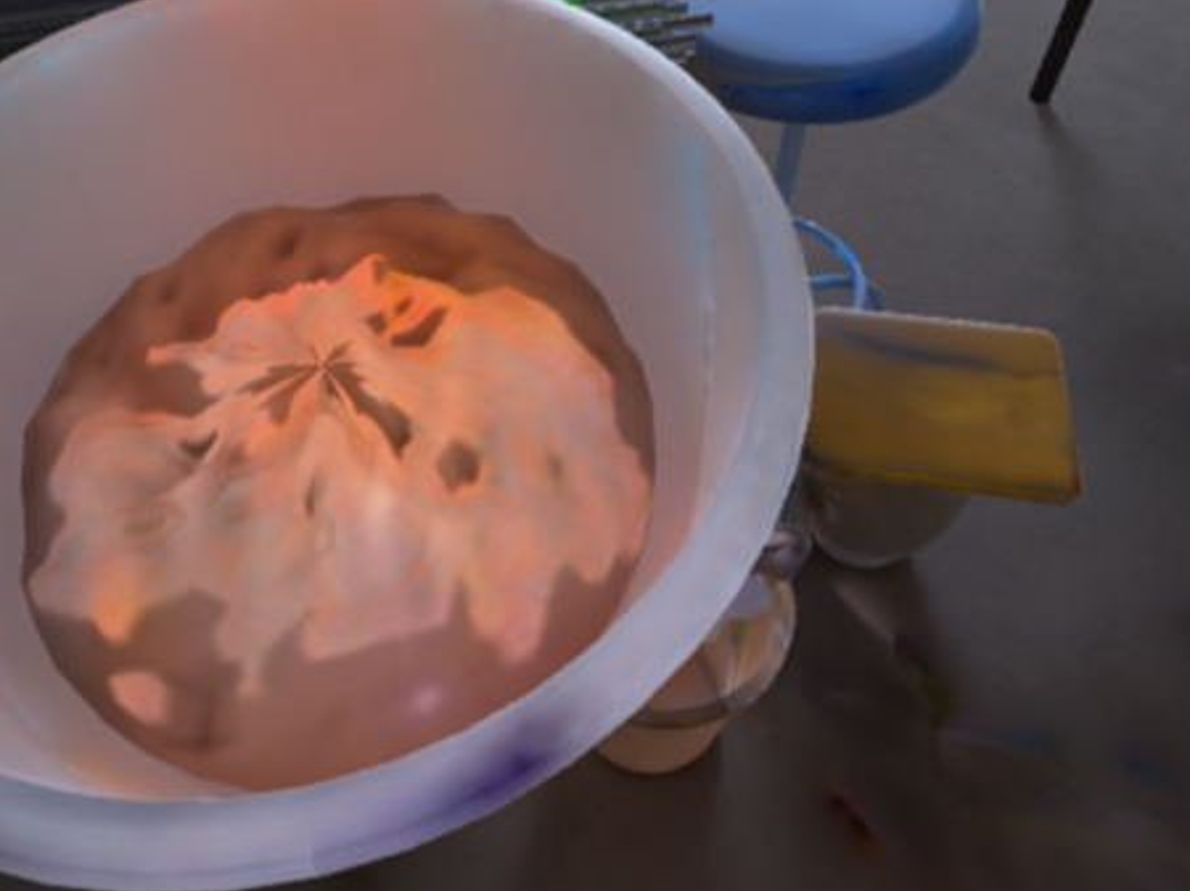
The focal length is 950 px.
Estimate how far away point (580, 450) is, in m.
0.253
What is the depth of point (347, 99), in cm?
33.4
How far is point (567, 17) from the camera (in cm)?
28.9
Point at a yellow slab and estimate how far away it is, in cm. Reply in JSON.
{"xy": [916, 400], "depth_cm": 97.3}
